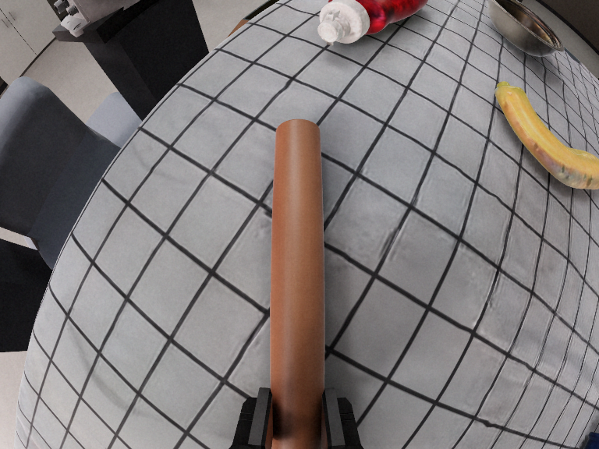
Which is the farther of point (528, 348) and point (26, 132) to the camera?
point (26, 132)

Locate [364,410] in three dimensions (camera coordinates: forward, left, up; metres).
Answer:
(0.117, -0.036, -0.102)

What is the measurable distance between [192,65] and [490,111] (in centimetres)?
45.1

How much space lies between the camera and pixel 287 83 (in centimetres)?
17.5

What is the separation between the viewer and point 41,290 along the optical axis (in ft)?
0.882

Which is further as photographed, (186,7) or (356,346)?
(186,7)

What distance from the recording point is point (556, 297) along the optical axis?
0.128 meters

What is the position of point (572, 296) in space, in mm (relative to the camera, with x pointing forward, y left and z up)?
(128, -225, -59)

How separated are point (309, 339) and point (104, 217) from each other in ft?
0.495

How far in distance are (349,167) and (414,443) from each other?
178mm

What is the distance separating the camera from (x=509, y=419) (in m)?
0.108

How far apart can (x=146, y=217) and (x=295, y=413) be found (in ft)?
0.453

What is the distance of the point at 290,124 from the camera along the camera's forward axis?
135 millimetres

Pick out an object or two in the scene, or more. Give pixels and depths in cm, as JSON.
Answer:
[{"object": "reddish-brown rod", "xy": [302, 280], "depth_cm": 11.2}, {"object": "metal bowl", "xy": [533, 39], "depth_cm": 17.2}, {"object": "yellow banana", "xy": [586, 166], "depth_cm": 13.2}]

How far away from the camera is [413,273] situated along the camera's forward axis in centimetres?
13.9

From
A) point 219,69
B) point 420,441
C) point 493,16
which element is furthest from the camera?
point 493,16

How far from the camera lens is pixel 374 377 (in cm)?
12.3

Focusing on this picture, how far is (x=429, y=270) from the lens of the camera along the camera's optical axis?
0.139 meters
